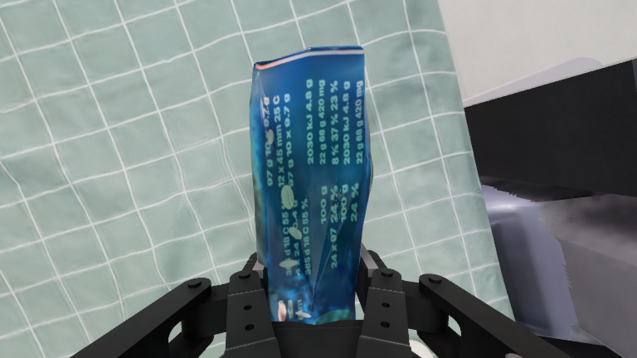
Q1. Could you estimate how far point 424,263 is from the camera?
A1. 242 millimeters

Q2. If you stretched a string from point 337,187 straight to the blue snack package at 318,137, how long would it be?
A2. 23 millimeters

Q3. How far away does the blue snack package at 318,137 sit from the point where this was shot?
A3. 104 millimeters

